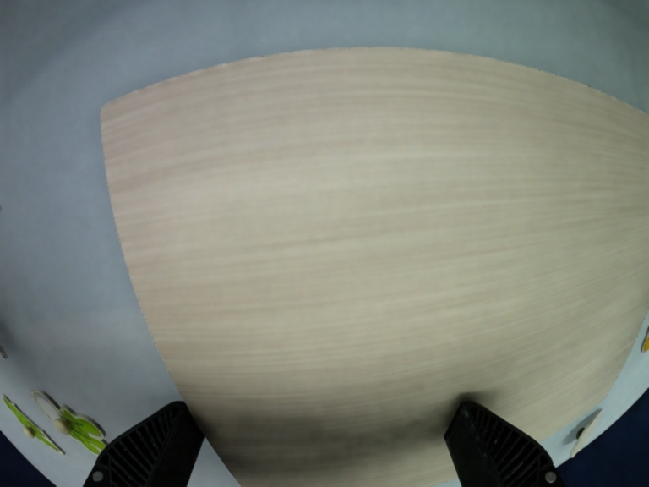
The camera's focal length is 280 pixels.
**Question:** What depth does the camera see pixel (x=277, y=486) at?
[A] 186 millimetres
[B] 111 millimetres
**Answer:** B

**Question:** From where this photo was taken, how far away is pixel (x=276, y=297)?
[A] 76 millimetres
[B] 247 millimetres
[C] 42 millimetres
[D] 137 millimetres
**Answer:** A

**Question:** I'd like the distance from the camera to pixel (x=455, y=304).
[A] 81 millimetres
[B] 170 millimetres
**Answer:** A

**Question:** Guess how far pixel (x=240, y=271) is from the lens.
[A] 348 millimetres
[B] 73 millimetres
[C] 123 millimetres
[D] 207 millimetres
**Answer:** B

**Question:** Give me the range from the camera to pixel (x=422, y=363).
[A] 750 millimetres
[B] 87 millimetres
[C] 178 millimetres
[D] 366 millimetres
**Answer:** B

